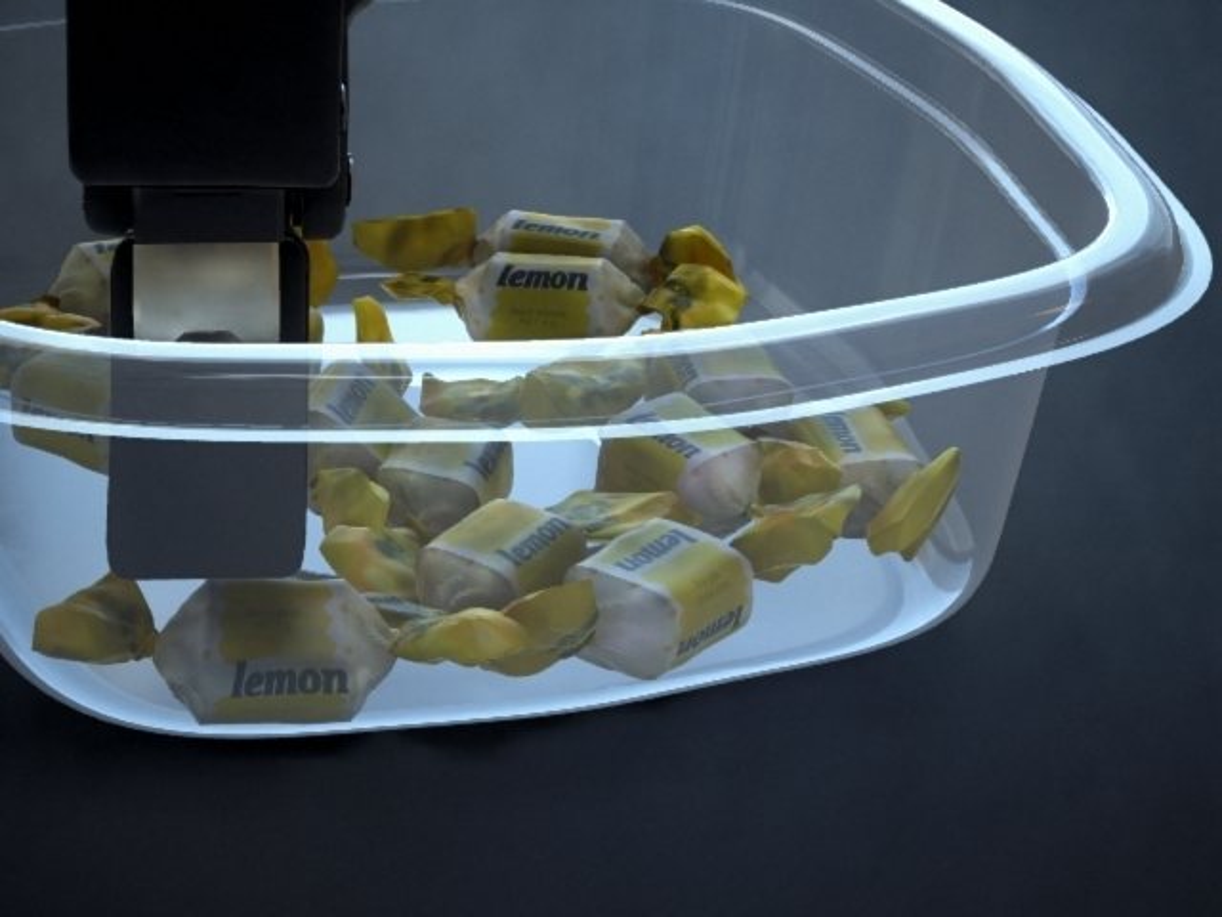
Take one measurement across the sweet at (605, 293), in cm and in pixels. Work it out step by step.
True size ~ 5.0 cm
Endpoints: (396, 299), (742, 290)
Size in pixels = sqrt((742 - 396)**2 + (299 - 290)**2) = 346 px
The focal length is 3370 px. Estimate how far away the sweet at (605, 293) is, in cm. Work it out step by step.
Depth = focal length * true size / size in pixels = 3370 * 5.0 / 346 = 48.7 cm
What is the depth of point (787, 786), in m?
0.384
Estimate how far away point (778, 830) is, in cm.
37.6
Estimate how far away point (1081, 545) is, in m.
0.442
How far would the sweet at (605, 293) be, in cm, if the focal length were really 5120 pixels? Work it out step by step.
Depth = focal length * true size / size in pixels = 5120 * 5.0 / 346 = 74.0 cm
